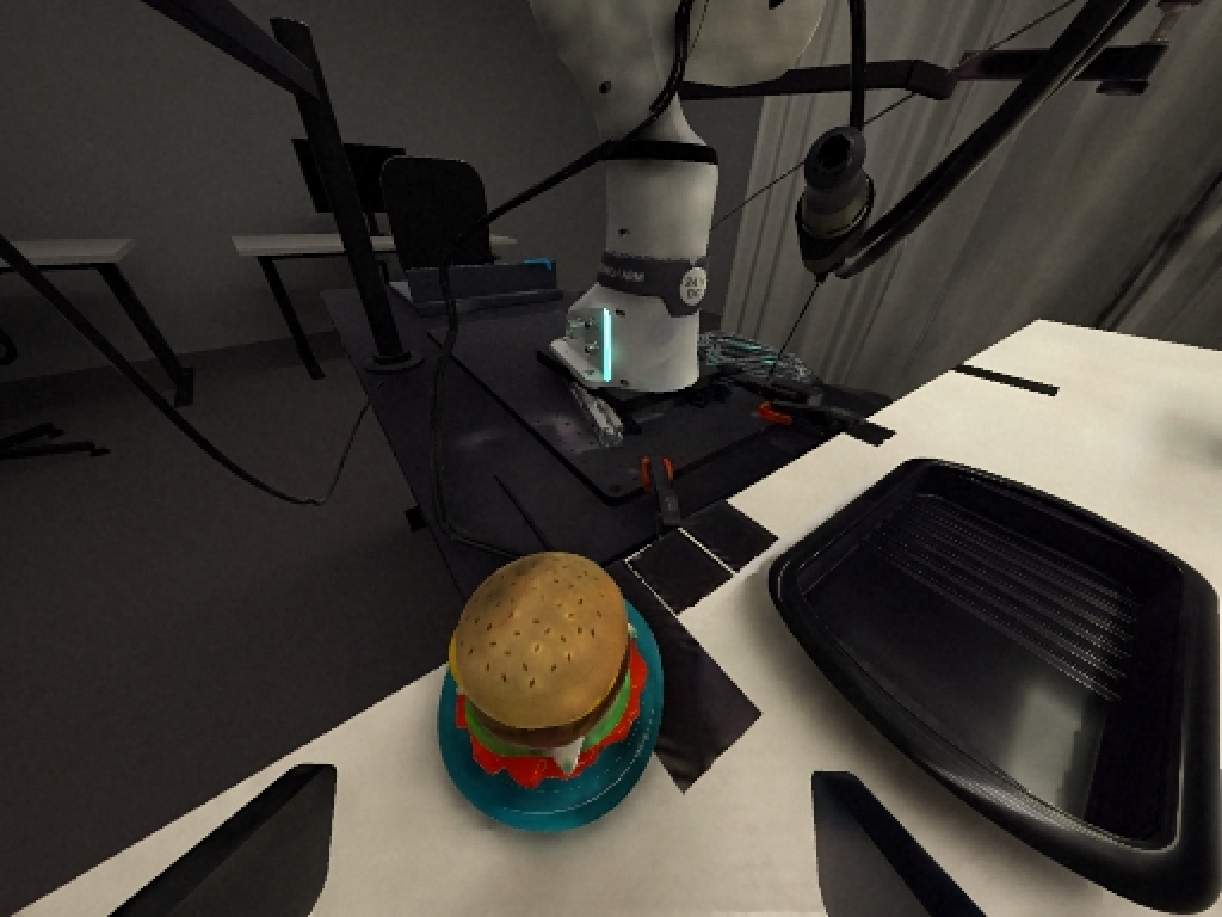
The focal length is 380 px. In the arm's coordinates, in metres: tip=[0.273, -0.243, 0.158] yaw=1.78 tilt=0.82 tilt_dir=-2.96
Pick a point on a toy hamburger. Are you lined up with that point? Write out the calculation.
Toy hamburger: pixel (533, 672)
Where the gripper would land if lowered vertically: (582, 866)
Gap right in the picture ≈ -0.016 m
Gap up in the picture ≈ 0.033 m
Picture right, in the arm's axes = (cos(yaw), sin(yaw)) = (cos(1.78), sin(1.78)) = (-0.208, 0.978)
Picture up, in the arm's axes = (-sin(yaw), cos(yaw)) = (-0.978, -0.208)
Move = gap right × picture right + gap up × picture up = -0.016 × (-0.208, 0.978) + 0.033 × (-0.978, -0.208) = (-0.029, -0.023) m
Target = tip + move = (0.273, -0.243) + (-0.029, -0.023) = (0.244, -0.266) m
Length of the move = √((-0.029)² + (-0.023)²) = 0.037 m
Lined up (within 0.02 m)? 0.037 ≥ 0.02, so no
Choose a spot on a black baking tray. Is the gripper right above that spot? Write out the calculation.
Black baking tray: pixel (1099, 722)
Where the gripper would land if lowered vertically: (582, 866)
Gap right in the picture ≈ 0.235 m
Gap up in the picture ≈ 0.047 m
Picture right, in the arm's axes = (cos(yaw), sin(yaw)) = (cos(1.78), sin(1.78)) = (-0.208, 0.978)
Picture up, in the arm's axes = (-sin(yaw), cos(yaw)) = (-0.978, -0.208)
Move = gap right × picture right + gap up × picture up = 0.235 × (-0.208, 0.978) + 0.047 × (-0.978, -0.208) = (-0.095, 0.220) m
Target = tip + move = (0.273, -0.243) + (-0.095, 0.220) = (0.178, -0.023) m
Length of the move = √((-0.095)² + 0.220²) = 0.240 m
Lined up (within 0.02 m)? 0.240 ≥ 0.02, so no
